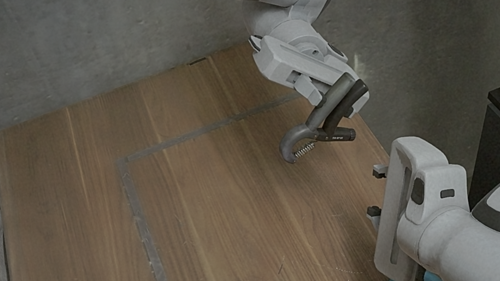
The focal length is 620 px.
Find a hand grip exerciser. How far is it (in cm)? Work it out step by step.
Pixel: (334, 102)
Opposite edges: (293, 164), (367, 87)
Apparent span = √((367 − 293)² + (164 − 87)²) = 107 px
Real span ≈ 15.4 cm
Depth = focal length × real span / apparent span = 620 × 15.4 / 107 = 89.2 cm
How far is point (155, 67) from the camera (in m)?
1.425
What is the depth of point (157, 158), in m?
1.270
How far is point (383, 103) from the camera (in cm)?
176.2
